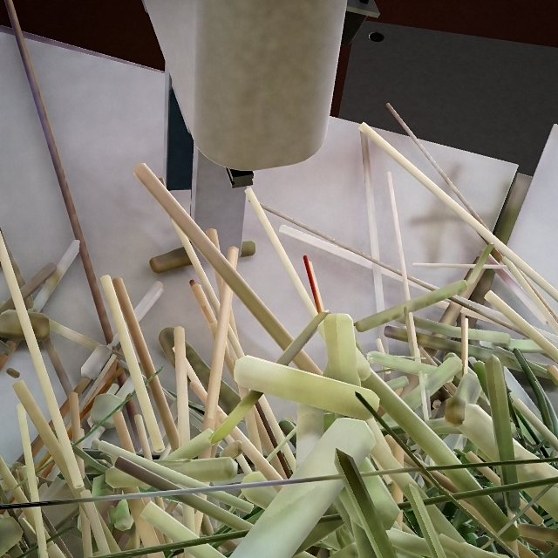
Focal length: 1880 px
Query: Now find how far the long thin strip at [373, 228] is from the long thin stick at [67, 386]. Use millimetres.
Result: 144 mm.
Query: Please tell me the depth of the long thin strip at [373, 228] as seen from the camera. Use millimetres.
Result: 759 mm.
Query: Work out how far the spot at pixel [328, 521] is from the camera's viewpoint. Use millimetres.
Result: 308 mm.
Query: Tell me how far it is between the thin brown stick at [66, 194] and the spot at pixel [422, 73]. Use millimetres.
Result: 782 mm.
